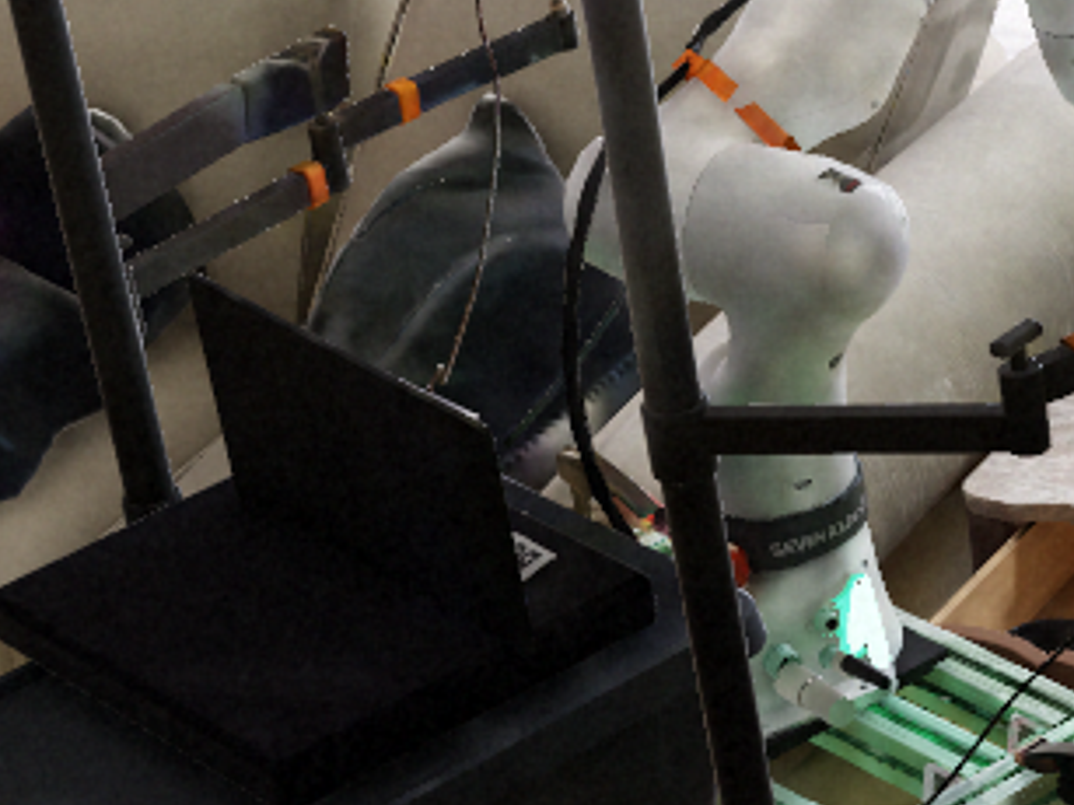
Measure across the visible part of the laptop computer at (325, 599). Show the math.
True size ≈ 26.9 cm
Endpoints: (220, 773), (447, 401)
Size in pixels = √((447 - 220)² + (773 - 401)²) = 436 px
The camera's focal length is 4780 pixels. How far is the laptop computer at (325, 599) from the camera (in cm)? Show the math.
Distance from the camera = focal length · true size / size in pixels = 4780 · 26.9 / 436 = 294.9 cm
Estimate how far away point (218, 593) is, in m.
3.102
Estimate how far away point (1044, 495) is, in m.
3.913
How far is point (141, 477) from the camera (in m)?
3.239
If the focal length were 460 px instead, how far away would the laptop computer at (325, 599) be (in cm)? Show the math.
Distance from the camera = focal length · true size / size in pixels = 460 · 26.9 / 436 = 28.4 cm
